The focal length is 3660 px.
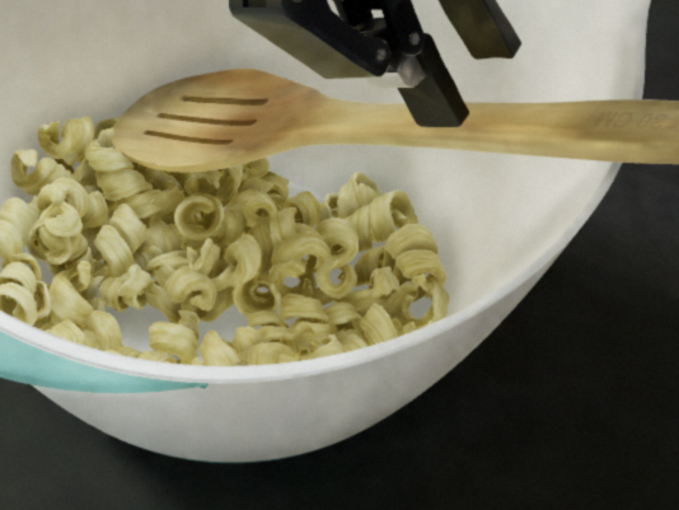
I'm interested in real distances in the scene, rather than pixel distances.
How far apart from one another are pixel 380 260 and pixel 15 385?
0.153 meters

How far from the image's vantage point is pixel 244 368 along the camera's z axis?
1234mm

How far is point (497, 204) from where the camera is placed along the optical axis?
141.5 centimetres

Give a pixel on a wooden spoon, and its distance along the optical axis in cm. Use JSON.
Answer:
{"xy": [239, 118], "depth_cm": 142.8}

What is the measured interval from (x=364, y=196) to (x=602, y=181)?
184 mm

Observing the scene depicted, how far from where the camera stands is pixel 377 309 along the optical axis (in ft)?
4.647

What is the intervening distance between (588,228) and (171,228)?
17.1cm

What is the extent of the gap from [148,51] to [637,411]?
24.2 centimetres

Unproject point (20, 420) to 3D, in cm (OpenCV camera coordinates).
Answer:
(-12.3, 6.4, 141.0)

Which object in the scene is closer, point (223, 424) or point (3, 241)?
point (223, 424)

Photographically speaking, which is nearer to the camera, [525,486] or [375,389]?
[375,389]

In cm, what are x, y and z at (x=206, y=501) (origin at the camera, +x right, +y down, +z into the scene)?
(-5.1, 9.4, 139.3)

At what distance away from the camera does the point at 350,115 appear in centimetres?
137.8

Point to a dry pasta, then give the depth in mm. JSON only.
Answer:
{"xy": [106, 243], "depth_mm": 1420}

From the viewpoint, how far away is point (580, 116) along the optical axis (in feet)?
4.270

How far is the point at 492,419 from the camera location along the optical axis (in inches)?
55.89

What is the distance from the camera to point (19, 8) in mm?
1417

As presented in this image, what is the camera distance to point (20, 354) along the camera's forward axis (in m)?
1.238
